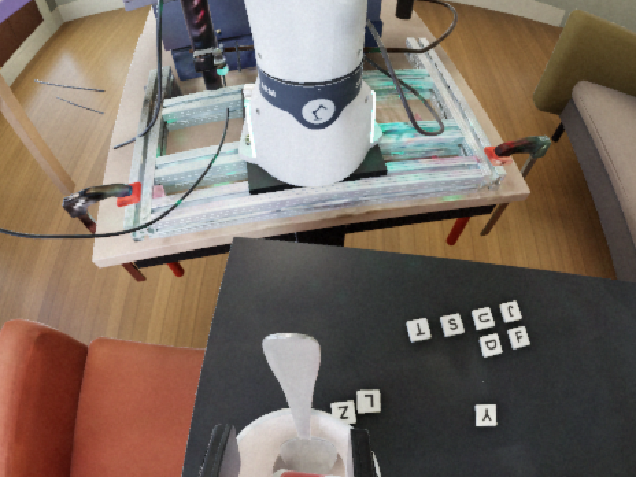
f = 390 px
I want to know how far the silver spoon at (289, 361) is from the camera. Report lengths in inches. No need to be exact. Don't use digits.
six inches
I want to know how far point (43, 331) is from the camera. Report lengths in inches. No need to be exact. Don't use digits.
twenty-five inches
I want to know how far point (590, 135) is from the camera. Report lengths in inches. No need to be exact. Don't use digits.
fifty-two inches
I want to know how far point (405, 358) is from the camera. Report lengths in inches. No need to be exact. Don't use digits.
thirteen inches
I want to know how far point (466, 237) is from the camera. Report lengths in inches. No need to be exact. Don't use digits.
fifty-six inches
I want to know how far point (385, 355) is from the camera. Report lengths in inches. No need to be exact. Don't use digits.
thirteen inches
